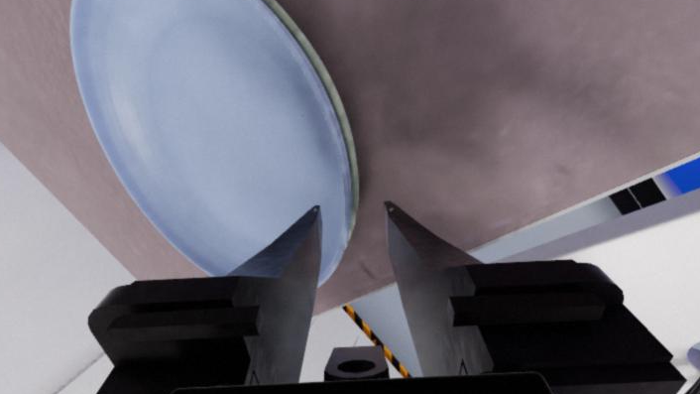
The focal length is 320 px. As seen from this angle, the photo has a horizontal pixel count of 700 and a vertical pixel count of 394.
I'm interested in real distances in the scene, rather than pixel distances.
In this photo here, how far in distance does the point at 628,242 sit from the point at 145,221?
0.372 metres

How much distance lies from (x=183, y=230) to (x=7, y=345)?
93.0 cm

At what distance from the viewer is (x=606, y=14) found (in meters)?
0.107

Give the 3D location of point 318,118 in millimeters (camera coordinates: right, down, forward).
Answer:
(-15, -38, 156)

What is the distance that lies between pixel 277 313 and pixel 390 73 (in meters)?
0.114

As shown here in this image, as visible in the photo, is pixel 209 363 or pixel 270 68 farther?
pixel 270 68

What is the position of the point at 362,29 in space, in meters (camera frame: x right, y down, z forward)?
(0.006, -0.075, 0.144)

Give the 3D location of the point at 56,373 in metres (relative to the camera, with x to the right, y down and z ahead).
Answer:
(-0.732, 0.440, 0.804)

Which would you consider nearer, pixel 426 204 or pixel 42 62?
pixel 426 204

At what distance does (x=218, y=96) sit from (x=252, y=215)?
80mm

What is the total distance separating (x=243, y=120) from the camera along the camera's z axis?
18.2cm

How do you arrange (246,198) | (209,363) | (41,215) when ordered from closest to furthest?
(209,363), (246,198), (41,215)

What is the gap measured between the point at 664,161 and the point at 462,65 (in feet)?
0.271

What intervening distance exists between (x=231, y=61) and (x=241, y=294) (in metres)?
0.143

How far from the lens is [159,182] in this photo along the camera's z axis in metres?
0.245

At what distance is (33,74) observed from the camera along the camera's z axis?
283 millimetres

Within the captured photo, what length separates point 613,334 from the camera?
0.053 m

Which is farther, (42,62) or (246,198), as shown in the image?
(42,62)

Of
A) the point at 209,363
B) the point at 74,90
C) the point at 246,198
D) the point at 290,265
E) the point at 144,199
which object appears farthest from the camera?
the point at 74,90

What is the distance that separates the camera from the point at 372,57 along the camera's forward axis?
0.484 feet

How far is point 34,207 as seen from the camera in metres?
0.923

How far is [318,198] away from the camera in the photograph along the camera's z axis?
183 mm

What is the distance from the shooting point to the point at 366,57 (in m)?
0.149
